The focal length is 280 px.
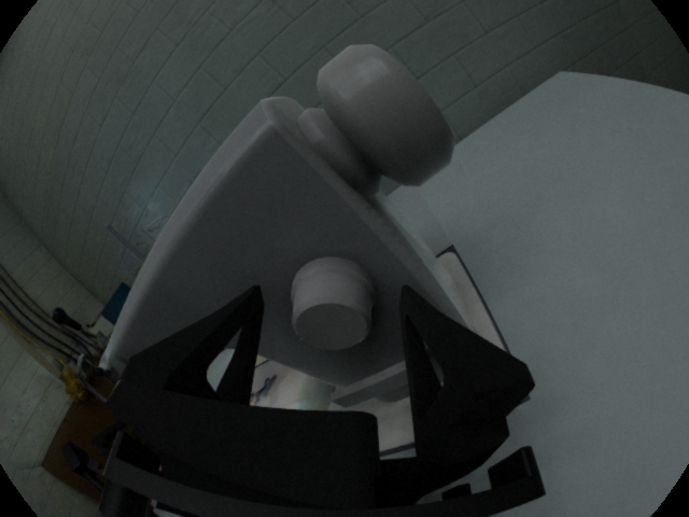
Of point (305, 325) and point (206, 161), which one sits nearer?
point (305, 325)

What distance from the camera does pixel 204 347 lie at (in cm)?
7.4

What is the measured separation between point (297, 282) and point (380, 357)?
8.3 cm

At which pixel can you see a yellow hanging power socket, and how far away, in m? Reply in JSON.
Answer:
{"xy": [76, 385], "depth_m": 0.447}

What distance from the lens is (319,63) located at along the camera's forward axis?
1.238ft

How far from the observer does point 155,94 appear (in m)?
0.380

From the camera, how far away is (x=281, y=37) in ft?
1.140

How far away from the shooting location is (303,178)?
0.359ft

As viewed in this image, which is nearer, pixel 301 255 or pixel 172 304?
pixel 301 255

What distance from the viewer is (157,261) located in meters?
0.137

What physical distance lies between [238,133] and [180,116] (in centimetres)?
45.7

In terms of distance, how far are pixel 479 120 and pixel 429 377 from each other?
19.32 inches

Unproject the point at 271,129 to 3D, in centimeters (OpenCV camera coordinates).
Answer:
(-2.9, -5.1, 9.8)

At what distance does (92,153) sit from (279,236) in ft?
2.256

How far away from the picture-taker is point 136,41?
0.308 meters

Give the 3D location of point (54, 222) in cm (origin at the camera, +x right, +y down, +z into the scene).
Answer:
(-91.5, -11.4, 51.9)

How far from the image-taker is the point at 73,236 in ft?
1.808

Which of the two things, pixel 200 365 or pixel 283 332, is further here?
pixel 283 332
